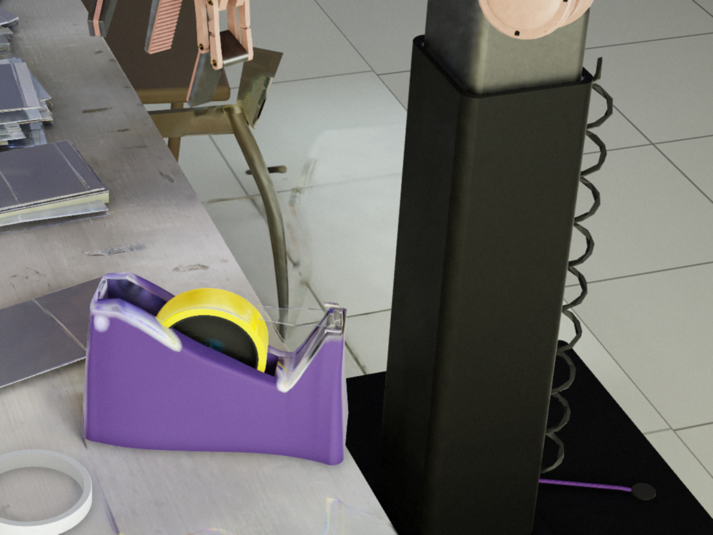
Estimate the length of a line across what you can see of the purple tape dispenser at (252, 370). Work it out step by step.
Physical span ≈ 19.5 cm
Opposite edges: (85, 356), (346, 378)
Span in the image = √((346 - 85)² + (378 - 356)²) = 262 px
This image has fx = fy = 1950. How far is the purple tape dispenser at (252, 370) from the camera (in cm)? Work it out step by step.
Distance = focal length × physical span / span in the image = 1950 × 19.5 / 262 = 145.1 cm
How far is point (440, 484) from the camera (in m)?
2.069
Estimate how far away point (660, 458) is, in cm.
230.7
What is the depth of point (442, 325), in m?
1.967
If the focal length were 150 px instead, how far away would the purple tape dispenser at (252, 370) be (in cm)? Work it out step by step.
Distance = focal length × physical span / span in the image = 150 × 19.5 / 262 = 11.2 cm
